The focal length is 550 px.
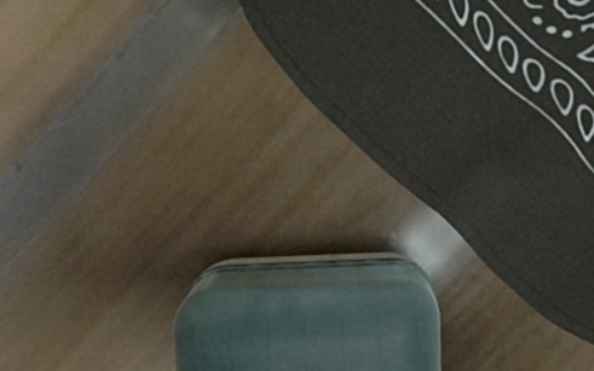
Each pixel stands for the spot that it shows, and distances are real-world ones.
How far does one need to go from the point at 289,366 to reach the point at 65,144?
0.106m

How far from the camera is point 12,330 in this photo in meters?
0.197

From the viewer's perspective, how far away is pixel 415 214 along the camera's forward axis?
182 mm

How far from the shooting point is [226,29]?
0.181 metres

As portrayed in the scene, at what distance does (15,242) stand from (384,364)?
13.1 cm

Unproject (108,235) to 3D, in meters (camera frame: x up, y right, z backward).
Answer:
(-0.017, -0.062, -0.191)

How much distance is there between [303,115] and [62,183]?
82 millimetres

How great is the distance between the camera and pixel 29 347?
197 millimetres

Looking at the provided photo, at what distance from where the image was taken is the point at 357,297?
0.462ft

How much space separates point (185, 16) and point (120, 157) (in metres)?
0.050

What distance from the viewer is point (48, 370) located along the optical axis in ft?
0.648

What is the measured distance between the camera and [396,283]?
0.472 ft

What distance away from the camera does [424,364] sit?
0.453ft

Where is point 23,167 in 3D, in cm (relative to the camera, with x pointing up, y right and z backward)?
(0.5, -8.8, -19.1)
